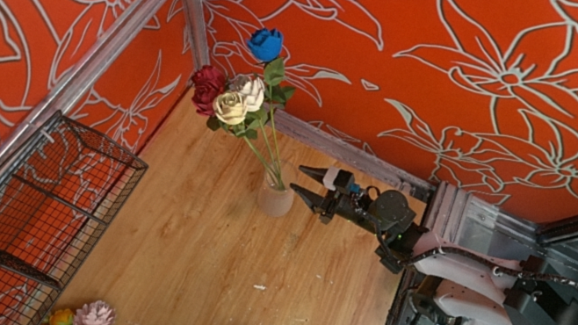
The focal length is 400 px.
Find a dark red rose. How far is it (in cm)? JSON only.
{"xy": [196, 78], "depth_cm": 64.4}
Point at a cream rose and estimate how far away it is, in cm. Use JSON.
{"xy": [234, 111], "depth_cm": 58.6}
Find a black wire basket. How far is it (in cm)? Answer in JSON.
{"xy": [16, 262], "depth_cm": 62.8}
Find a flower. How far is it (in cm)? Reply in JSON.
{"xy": [263, 46], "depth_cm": 63.2}
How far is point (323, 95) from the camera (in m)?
1.009
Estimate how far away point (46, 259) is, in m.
0.873
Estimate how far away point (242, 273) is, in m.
0.936
